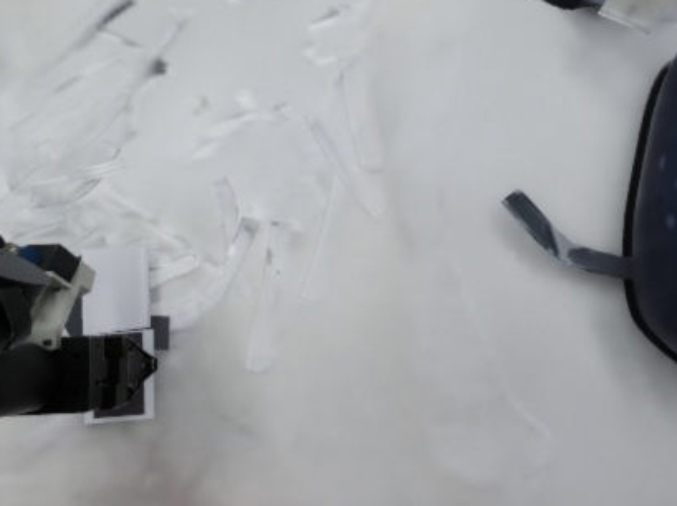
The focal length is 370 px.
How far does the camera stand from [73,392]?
0.338 m

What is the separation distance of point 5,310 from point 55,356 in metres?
0.105

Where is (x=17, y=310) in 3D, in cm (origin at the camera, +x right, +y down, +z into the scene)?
(-18.9, 4.2, 26.2)

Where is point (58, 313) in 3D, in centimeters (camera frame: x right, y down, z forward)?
(-22.9, 6.1, 35.9)

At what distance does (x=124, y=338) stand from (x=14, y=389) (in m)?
0.082

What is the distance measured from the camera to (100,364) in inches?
13.72

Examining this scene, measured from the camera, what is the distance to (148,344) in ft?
1.438

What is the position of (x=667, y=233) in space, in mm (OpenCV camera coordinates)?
(290, -15, 276)

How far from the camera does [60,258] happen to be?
37.6 centimetres

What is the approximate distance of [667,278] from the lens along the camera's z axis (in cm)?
26.9

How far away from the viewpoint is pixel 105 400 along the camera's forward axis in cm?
34.8

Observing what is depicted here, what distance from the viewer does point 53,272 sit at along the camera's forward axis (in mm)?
368

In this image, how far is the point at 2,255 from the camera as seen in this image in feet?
0.956

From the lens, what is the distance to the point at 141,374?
1.331 feet
